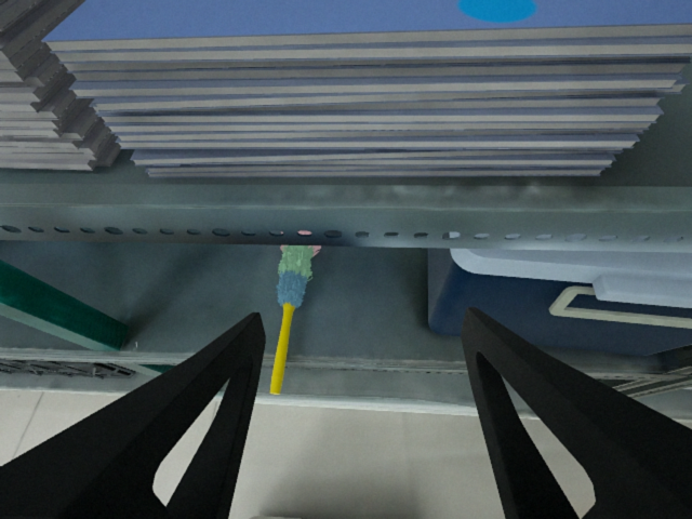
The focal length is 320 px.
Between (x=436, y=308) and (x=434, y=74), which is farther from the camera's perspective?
(x=436, y=308)

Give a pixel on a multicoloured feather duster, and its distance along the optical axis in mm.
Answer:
(294, 292), 576 mm

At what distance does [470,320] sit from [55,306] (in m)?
0.597

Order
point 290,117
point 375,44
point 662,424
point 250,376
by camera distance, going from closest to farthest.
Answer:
point 662,424 → point 250,376 → point 375,44 → point 290,117

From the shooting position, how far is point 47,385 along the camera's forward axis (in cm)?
98.5

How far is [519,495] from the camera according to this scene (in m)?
0.079

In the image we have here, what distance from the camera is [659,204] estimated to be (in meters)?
0.173

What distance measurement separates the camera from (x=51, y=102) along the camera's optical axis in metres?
0.176

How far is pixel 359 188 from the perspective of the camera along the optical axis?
19.0 cm

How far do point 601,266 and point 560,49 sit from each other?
25.4 cm

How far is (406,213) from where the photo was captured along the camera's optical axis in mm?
186

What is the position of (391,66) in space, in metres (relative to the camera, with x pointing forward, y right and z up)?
(0.142, 0.021, 0.087)

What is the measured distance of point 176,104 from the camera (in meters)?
0.157

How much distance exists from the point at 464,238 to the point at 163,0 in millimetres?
206

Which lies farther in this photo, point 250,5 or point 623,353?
point 623,353

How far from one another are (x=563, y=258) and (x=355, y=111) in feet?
0.873

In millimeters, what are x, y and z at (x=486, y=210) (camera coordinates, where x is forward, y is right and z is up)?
(178, 79, 28)

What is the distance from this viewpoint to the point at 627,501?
0.046 meters
